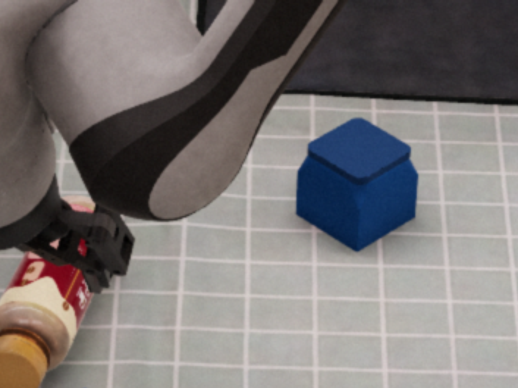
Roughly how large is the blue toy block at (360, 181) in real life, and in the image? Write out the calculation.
True size ~ 8.4 cm
Opposite edges: (328, 235), (389, 134)
Apparent size = sqrt((389 - 328)**2 + (235 - 134)**2) = 118 px
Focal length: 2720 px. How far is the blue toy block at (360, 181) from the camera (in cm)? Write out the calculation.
Distance from the camera = focal length * true size / apparent size = 2720 * 8.4 / 118 = 193.6 cm
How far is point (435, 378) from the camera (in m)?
1.83
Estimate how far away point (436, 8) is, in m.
2.18
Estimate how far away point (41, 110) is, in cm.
155.9
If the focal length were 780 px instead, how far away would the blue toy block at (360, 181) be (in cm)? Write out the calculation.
Distance from the camera = focal length * true size / apparent size = 780 * 8.4 / 118 = 55.5 cm
